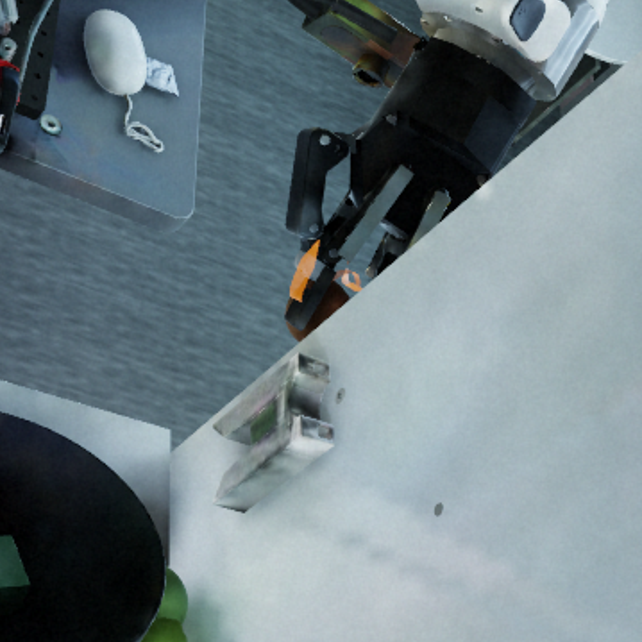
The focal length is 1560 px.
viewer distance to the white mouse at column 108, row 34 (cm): 136.8
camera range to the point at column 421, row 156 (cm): 85.7
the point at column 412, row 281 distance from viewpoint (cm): 67.6
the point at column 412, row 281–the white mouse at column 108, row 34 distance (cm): 76.6
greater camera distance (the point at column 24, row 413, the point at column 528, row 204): point at column 24, row 413
